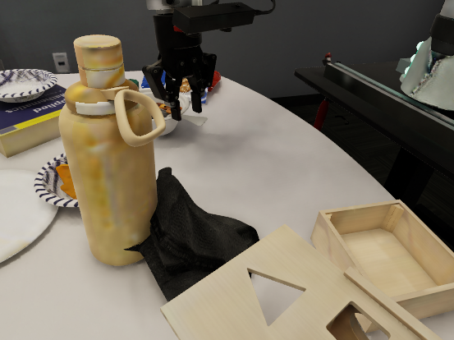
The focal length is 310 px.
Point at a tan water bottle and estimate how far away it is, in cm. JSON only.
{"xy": [94, 144], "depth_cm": 28.7}
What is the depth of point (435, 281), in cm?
39.7
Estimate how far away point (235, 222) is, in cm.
42.8
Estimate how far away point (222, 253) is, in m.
0.381
